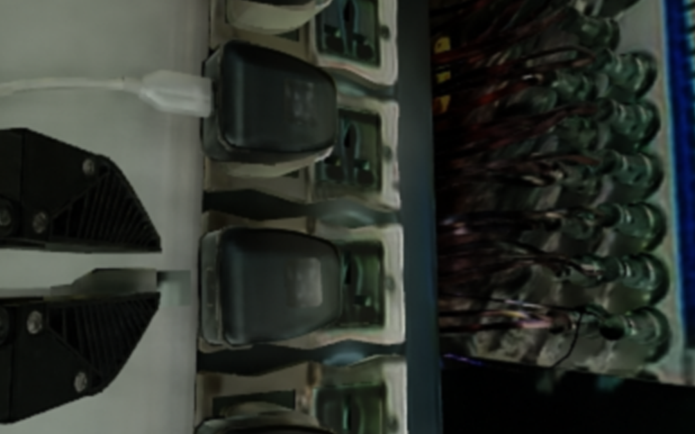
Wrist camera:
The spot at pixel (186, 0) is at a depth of 270 mm.
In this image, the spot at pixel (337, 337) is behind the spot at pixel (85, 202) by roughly 139 mm.
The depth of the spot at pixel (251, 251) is 209 mm.
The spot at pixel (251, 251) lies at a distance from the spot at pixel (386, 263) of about 113 mm.
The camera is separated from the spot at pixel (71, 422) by 224 mm.
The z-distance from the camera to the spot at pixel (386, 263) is 308 mm.
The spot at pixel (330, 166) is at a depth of 297 mm.
